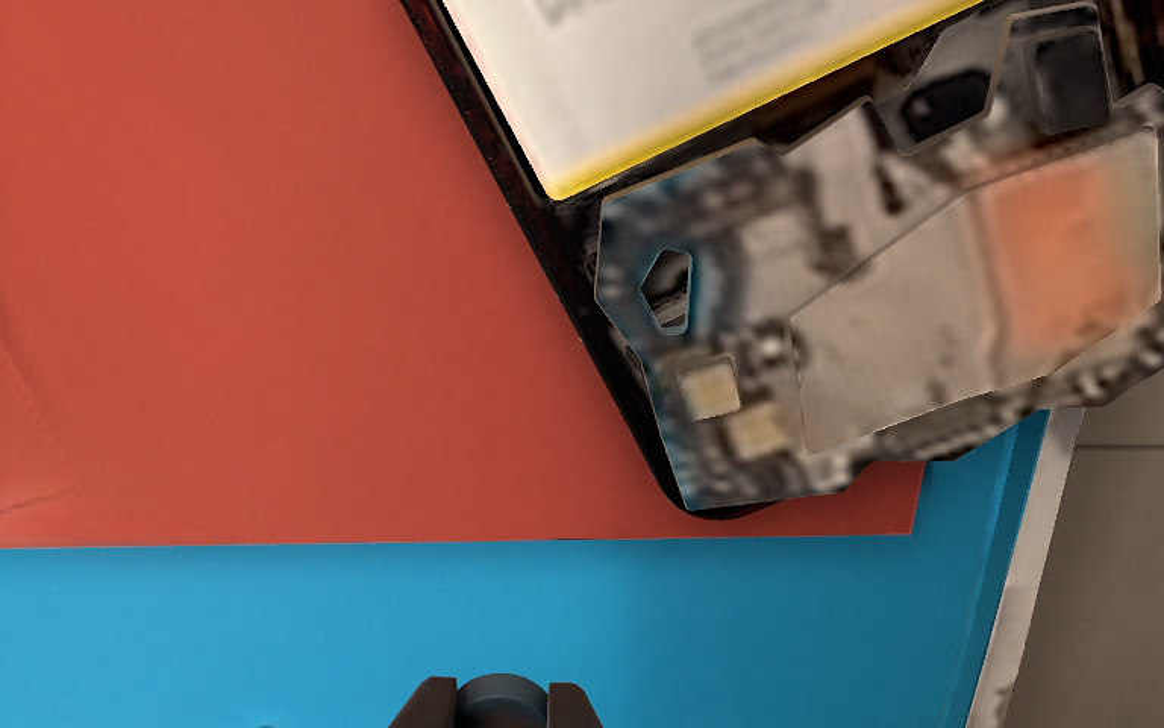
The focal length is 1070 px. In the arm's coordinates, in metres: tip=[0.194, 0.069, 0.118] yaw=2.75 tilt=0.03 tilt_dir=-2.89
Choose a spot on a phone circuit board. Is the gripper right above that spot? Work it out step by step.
Phone circuit board: at (961, 288)
Spot straight below the gripper: (509, 502)
Gap right in the image ≈ 0.049 m
Gap up in the image ≈ 0.038 m
Image right, in the arm's axes = (cos(yaw), sin(yaw)) = (cos(2.75), sin(2.75)) = (-0.924, 0.382)
Image up, in the arm's axes = (-sin(yaw), cos(yaw)) = (-0.382, -0.924)
Move = gap right × image right + gap up × image up = 0.049 × (-0.924, 0.382) + 0.038 × (-0.382, -0.924) = (-0.060, -0.016) m
New position = tip + move = (0.194, 0.069) + (-0.060, -0.016) = (0.134, 0.053) m
Length of the move = √((-0.060)² + (-0.016)²) = 0.062 m
Lined up (within 0.02 m)? 0.062 ≥ 0.02, so no
